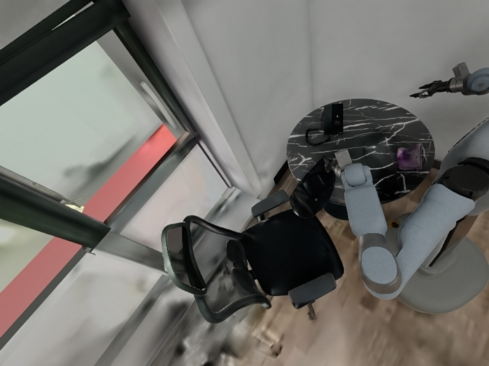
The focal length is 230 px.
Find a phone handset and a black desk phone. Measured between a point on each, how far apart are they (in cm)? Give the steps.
Phone handset: pixel (326, 121), depth ≈ 146.7 cm
Black desk phone: pixel (337, 110), depth ≈ 145.3 cm
Difference in the image plane ≈ 9.2 cm
Depth difference = 146.7 − 145.3 = 1.4 cm
Distance = √(difference in the image plane² + depth difference²) = √(9.2² + 1.4²) = 9.3 cm
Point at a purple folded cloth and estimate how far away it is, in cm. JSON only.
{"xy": [410, 158], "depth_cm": 122.1}
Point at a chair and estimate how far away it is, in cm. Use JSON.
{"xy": [300, 255], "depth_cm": 139.0}
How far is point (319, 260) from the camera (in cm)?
134.3
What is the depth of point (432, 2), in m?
1.15
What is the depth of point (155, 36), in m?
0.96
